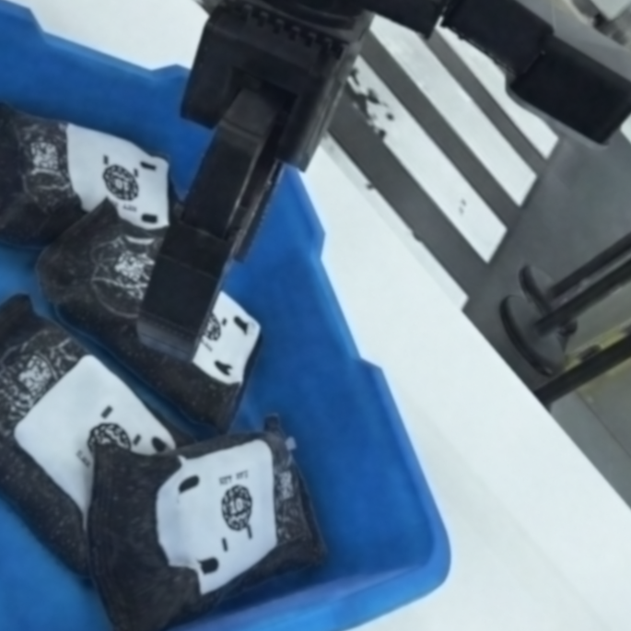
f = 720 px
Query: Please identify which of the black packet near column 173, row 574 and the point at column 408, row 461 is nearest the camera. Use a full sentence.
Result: Of the point at column 408, row 461 and the black packet near column 173, row 574, the one nearer the lens is the black packet near column 173, row 574.
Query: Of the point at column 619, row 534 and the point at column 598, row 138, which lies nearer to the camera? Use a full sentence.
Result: In the depth comparison of the point at column 619, row 534 and the point at column 598, row 138, the closer one is the point at column 598, row 138.
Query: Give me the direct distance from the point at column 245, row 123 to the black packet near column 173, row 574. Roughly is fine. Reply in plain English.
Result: Straight-line distance, the point at column 245, row 123 to the black packet near column 173, row 574: 18 centimetres.
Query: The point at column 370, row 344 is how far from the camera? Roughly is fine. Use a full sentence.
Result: The point at column 370, row 344 appears at a camera distance of 55 centimetres.
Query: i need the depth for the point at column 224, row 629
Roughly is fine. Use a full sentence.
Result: Measured from the camera, the point at column 224, row 629 is 28 centimetres away.
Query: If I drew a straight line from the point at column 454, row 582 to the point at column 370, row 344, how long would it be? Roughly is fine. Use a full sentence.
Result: The distance from the point at column 454, row 582 to the point at column 370, row 344 is 17 centimetres.
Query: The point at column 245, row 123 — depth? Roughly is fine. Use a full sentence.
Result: The camera's distance to the point at column 245, row 123 comes out to 25 centimetres.
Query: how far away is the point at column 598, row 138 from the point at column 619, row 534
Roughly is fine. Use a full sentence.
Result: The distance separating the point at column 619, row 534 and the point at column 598, row 138 is roughly 50 centimetres.
